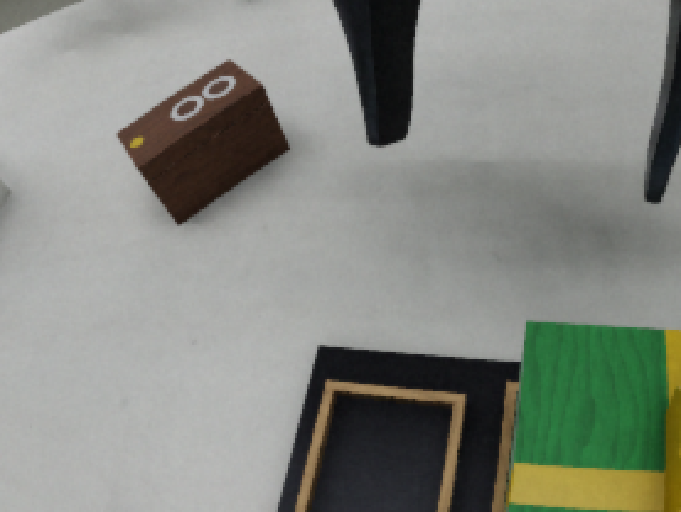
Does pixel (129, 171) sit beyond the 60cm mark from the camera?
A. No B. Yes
A.
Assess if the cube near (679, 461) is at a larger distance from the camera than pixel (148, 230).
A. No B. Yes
A.
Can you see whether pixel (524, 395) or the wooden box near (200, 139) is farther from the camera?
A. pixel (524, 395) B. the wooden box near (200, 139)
B.
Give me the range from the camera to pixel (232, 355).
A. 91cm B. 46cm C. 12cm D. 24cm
D.
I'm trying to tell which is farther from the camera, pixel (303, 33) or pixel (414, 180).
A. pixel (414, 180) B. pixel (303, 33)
B.
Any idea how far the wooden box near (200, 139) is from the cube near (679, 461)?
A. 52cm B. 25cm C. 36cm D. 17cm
B.
